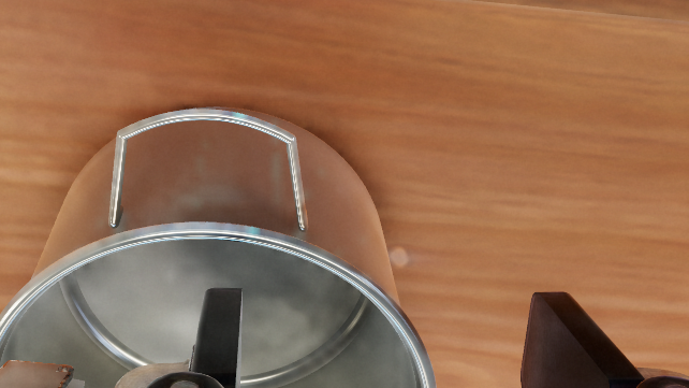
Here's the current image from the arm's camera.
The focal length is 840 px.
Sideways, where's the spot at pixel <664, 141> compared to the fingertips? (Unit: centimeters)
right 8.2
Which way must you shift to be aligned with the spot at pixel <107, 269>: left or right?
left
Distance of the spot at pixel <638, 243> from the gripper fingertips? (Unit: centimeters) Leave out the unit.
10.3
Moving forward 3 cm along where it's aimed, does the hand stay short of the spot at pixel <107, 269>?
yes
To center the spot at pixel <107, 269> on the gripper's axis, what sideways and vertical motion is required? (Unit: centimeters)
left 6.6; down 1.3
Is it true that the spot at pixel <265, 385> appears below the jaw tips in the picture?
yes
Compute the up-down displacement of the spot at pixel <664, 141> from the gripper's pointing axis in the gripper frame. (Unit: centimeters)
up 2.3
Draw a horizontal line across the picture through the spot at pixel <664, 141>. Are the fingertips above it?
no
